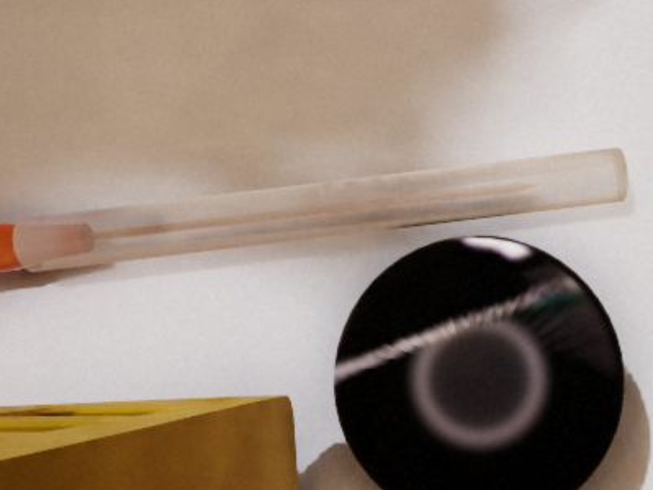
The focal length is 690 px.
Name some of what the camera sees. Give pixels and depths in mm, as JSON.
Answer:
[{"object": "black cap", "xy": [493, 430], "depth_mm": 67}]

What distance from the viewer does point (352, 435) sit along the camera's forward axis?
0.228 ft

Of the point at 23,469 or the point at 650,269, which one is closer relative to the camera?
the point at 23,469

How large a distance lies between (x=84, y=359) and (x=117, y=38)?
1.75 inches

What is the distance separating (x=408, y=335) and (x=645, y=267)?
0.04 m

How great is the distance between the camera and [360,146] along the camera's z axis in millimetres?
96

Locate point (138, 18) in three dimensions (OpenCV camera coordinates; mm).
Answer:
(-25, -31, 105)

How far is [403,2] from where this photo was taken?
0.322ft

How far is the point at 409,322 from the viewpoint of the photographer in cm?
7.0

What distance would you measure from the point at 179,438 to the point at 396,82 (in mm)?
66

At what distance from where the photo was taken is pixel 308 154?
0.10m

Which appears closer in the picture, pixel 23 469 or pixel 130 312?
pixel 23 469

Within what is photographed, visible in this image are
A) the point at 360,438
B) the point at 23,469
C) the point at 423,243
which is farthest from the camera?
the point at 423,243

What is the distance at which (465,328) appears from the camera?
69mm

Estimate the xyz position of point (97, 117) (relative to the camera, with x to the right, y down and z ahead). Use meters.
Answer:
(-0.031, -0.017, 0.103)

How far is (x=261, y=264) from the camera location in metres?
0.10

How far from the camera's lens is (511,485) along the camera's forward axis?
6.6 centimetres

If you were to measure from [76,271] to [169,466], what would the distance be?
6.4 cm
